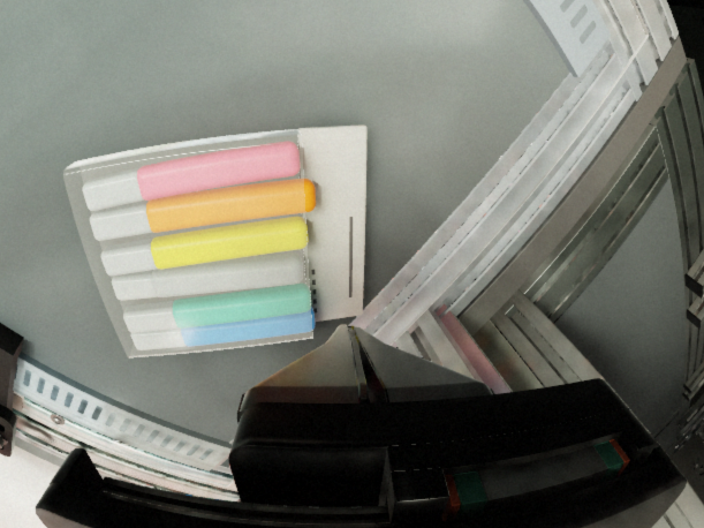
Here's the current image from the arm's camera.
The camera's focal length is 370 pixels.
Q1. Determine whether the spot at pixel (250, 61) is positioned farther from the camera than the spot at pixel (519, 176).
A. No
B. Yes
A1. A

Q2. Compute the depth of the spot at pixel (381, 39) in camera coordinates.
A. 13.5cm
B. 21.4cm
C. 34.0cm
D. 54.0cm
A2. A

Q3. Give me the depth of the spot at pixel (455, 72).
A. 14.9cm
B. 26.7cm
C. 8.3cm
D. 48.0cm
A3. A

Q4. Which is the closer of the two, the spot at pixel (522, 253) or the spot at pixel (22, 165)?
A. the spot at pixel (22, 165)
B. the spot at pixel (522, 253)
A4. A

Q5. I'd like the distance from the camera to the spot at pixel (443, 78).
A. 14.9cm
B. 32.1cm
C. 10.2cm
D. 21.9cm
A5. A

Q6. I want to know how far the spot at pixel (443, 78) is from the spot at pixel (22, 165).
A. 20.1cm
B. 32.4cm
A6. A

